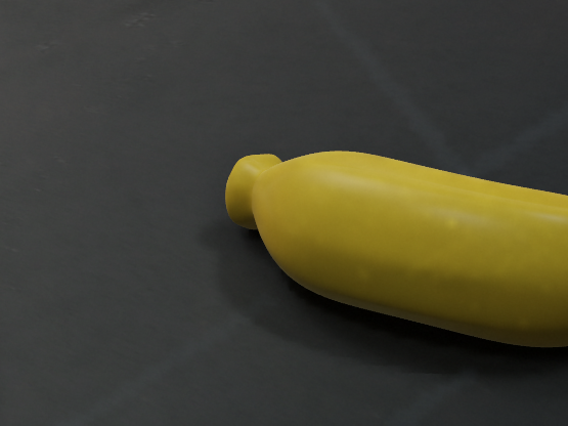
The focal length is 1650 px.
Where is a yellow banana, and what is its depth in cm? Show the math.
Position in the image: (422, 250)
Edge pixels: (432, 326), (464, 175)
Span in the image = √((464 − 432)² + (326 − 175)²) = 154 px
Actual span ≈ 3.0 cm
Distance = focal length × actual span / span in the image = 1650 × 3.0 / 154 = 32.1 cm
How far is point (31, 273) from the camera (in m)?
0.345
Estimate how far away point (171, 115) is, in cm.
40.6
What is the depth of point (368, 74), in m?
0.426
